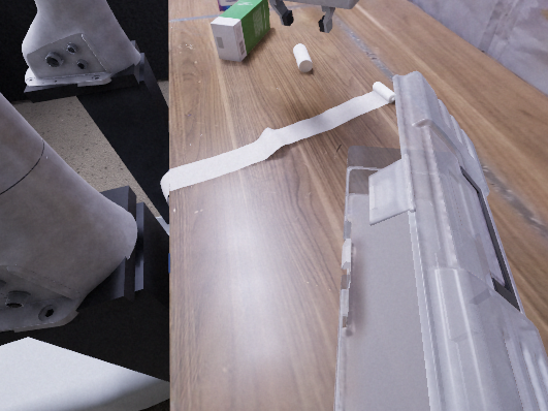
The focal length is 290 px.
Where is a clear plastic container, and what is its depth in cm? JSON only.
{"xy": [451, 276], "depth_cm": 15.2}
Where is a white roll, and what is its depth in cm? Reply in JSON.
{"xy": [302, 59], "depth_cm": 62.2}
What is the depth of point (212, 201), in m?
0.418
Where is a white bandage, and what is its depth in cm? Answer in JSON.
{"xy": [276, 136], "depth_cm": 47.8}
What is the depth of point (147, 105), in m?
0.674
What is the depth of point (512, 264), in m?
0.353
